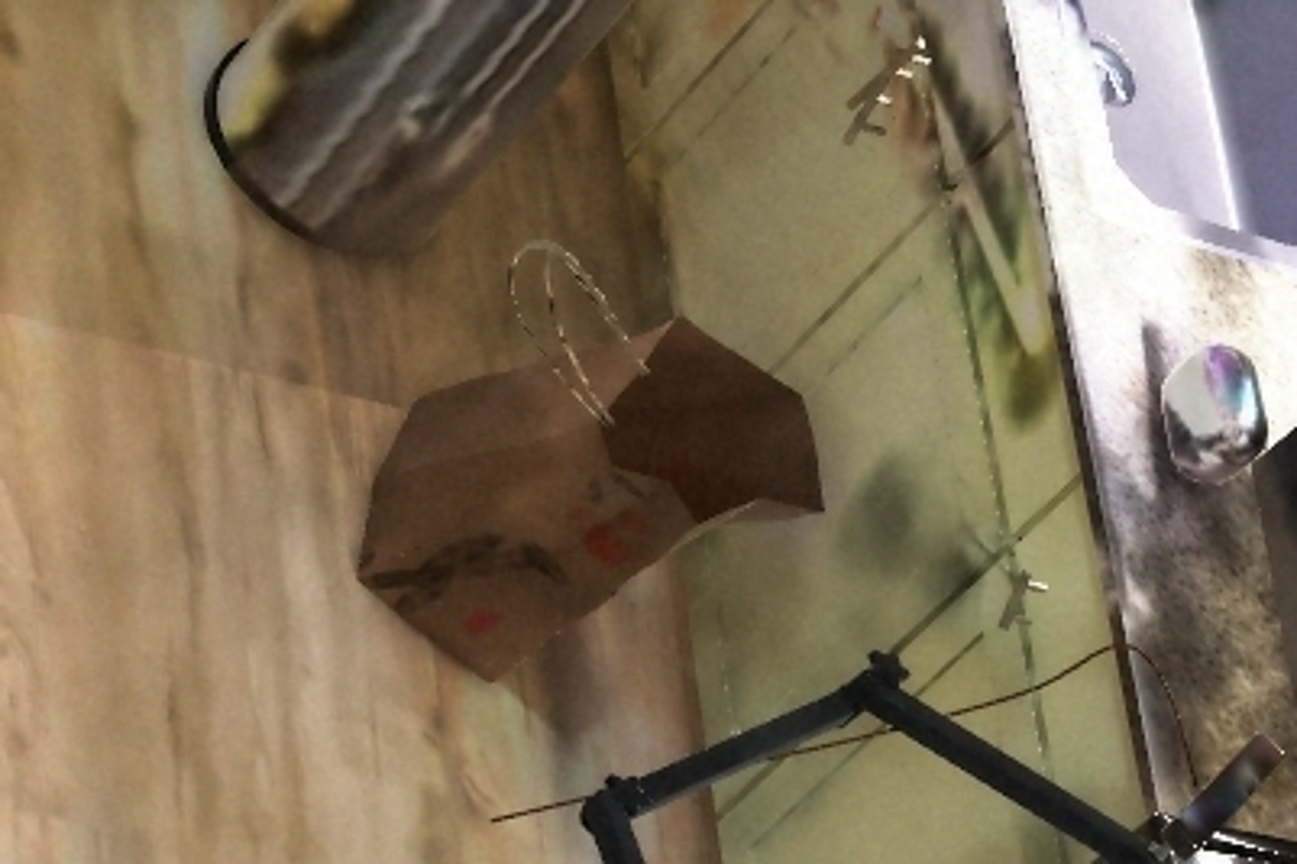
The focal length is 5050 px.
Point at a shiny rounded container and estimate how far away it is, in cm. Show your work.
Location: (1204, 415)
Edges: (1201, 346), (1227, 478)
Span in pixels = √((1227 - 1201)² + (478 - 346)²) = 135 px
Physical span ≈ 13.2 cm
Distance from the camera = focal length · physical span / span in pixels = 5050 · 13.2 / 135 = 493.8 cm
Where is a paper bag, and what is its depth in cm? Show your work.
Location: (674, 454)
Edges: (471, 669), (704, 330)
Span in pixels = √((704 - 471)² + (669 - 330)²) = 411 px
Physical span ≈ 45.4 cm
Distance from the camera = focal length · physical span / span in pixels = 5050 · 45.4 / 411 = 557.8 cm
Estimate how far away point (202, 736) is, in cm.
515.1
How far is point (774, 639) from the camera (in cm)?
534.7
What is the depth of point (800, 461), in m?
5.279
